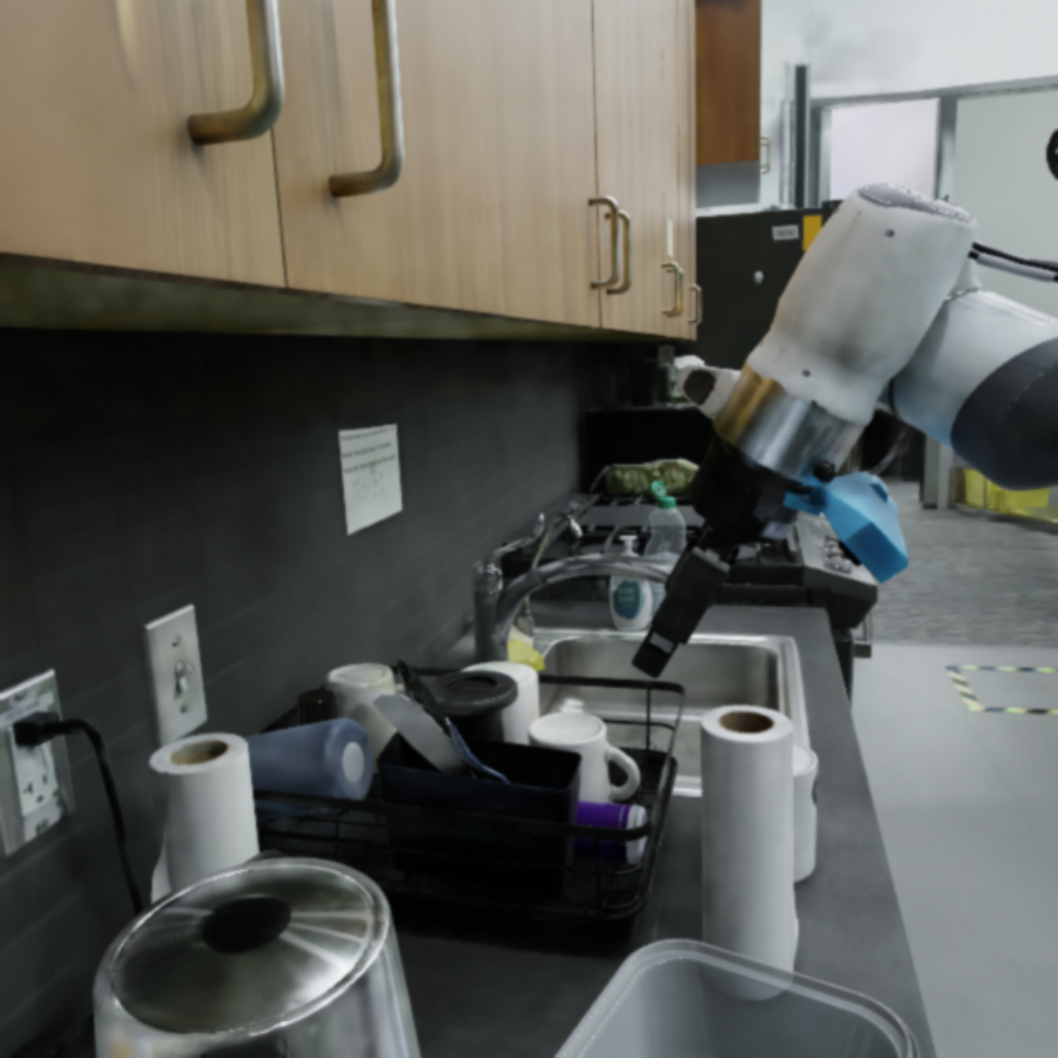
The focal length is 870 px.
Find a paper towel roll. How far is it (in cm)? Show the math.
Location: (754, 834)
Edge pixels: (702, 839), (793, 838)
Size in pixels = √((793 - 702)² + (839 - 838)²) = 91 px
True size ≈ 6.5 cm
Depth = focal length × true size / size in pixels = 870 × 6.5 / 91 = 62.1 cm
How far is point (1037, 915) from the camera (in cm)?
205.3
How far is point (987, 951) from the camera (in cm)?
193.8
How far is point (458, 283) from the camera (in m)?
0.581
